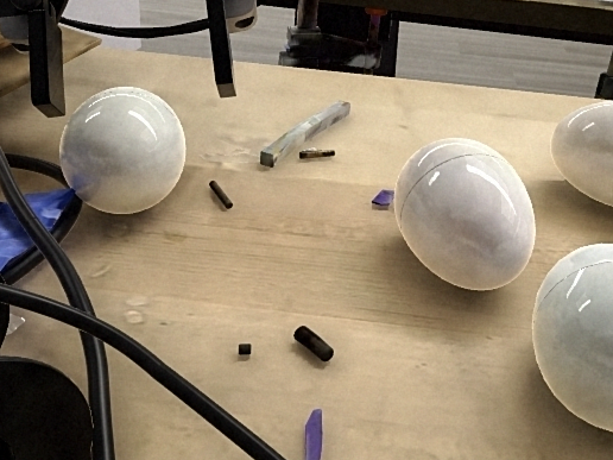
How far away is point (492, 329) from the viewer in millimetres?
254

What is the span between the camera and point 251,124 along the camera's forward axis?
38.1 centimetres

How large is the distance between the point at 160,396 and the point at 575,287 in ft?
0.38

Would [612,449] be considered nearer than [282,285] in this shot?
Yes

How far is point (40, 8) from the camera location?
30.6 cm

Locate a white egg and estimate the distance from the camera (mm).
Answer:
[132, 133], 275 mm

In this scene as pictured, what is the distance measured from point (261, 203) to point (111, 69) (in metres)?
0.17

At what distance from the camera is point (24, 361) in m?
0.16

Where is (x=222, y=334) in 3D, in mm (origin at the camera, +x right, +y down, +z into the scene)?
(-25, 31, 246)

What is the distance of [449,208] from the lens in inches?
9.83

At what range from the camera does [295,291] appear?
26.7 centimetres

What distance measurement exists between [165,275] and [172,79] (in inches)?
7.28

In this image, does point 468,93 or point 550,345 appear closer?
point 550,345

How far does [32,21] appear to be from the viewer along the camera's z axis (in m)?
0.30

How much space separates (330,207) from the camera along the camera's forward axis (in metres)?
0.32

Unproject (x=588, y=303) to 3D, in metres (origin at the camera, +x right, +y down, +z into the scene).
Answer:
(0.072, 0.019, 0.200)

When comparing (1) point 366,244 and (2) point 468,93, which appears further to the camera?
(2) point 468,93

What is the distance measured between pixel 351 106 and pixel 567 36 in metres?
0.47
